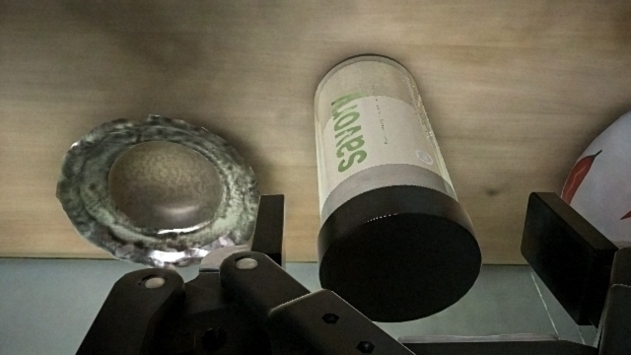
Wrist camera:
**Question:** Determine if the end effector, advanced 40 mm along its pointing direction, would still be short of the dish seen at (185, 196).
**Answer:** yes

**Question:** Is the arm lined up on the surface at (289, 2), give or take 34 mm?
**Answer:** no

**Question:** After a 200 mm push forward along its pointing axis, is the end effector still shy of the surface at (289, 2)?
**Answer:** no

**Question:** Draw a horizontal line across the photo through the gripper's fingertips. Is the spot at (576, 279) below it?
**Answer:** Yes.

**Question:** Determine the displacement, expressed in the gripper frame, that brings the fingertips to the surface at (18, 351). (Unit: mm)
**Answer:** The fingertips need to go 172 mm left, 109 mm down and 72 mm forward.

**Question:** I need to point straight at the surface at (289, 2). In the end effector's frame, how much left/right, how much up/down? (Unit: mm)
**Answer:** The in-plane displacement from the gripper axis to the surface at (289, 2) amounts to 34 mm left and 57 mm up.

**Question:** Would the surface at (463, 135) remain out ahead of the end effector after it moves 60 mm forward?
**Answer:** yes

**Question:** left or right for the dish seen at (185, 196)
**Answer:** The dish seen at (185, 196)? left.

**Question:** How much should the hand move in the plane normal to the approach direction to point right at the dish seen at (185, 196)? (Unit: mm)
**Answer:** The sideways and vertical offset from the gripper's axis to the dish seen at (185, 196) is 89 mm left and 40 mm down.

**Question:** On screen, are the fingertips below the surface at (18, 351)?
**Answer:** No.

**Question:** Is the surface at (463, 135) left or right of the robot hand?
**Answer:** I'm going with right.

